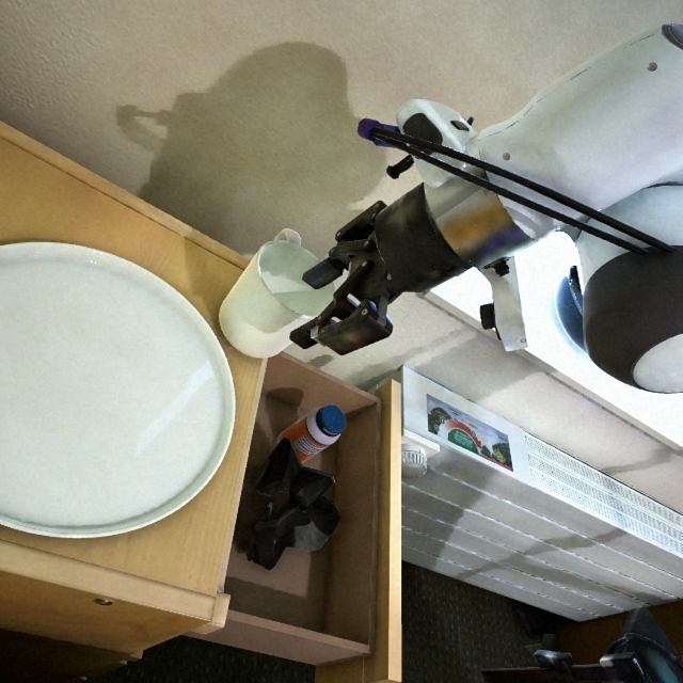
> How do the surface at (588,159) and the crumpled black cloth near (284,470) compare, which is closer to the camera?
surface at (588,159)
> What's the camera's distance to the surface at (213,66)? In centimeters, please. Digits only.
61.0
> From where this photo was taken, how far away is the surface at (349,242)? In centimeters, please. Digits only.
49.8
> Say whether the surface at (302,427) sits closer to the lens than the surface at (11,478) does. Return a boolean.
false
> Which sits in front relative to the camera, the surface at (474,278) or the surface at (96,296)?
surface at (96,296)
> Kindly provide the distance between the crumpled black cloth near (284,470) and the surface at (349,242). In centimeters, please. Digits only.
32.4
